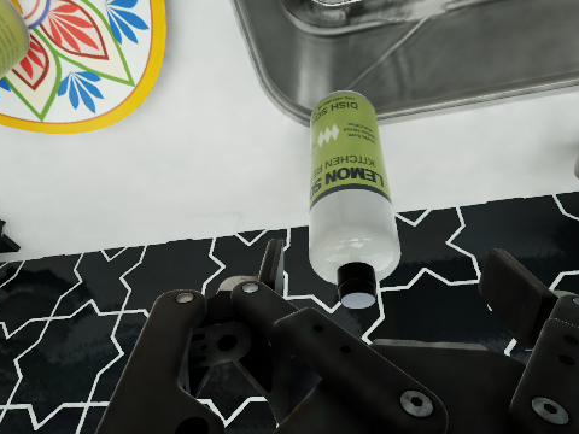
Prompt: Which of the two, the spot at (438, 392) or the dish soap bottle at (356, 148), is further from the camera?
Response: dish soap bottle at (356, 148)

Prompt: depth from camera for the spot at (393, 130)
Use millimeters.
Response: 363

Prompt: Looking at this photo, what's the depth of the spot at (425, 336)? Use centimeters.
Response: 35.2

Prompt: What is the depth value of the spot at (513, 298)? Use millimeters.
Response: 132

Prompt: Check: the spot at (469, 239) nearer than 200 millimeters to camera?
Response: no

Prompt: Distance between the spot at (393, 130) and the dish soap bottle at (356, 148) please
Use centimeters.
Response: 11.1

